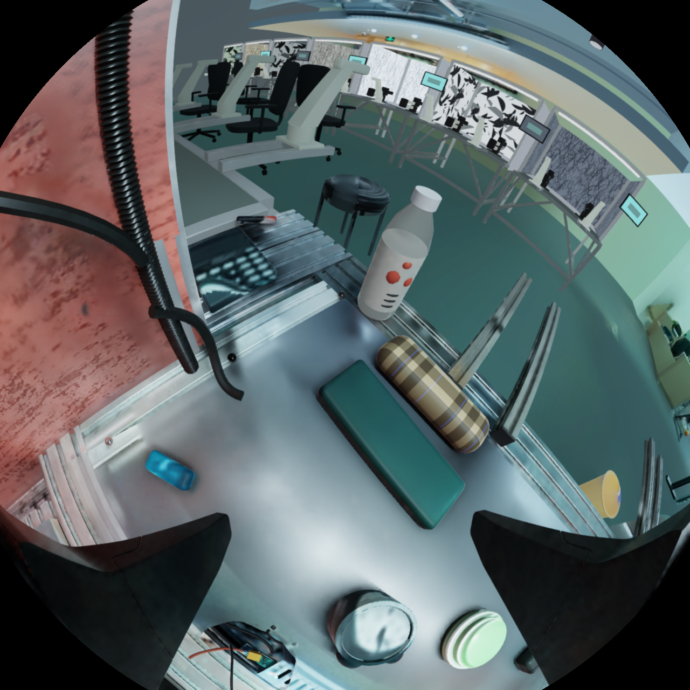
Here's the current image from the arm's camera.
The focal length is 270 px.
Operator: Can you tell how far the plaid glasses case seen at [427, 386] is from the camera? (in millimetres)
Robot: 301 millimetres
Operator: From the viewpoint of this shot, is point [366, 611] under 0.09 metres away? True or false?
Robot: false
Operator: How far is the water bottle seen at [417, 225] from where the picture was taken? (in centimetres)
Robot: 26.8 centimetres
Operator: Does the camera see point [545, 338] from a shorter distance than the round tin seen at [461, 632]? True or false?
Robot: false
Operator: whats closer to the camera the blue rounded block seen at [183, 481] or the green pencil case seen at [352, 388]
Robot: the blue rounded block
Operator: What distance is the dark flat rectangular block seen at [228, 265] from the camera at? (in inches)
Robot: 14.5 inches
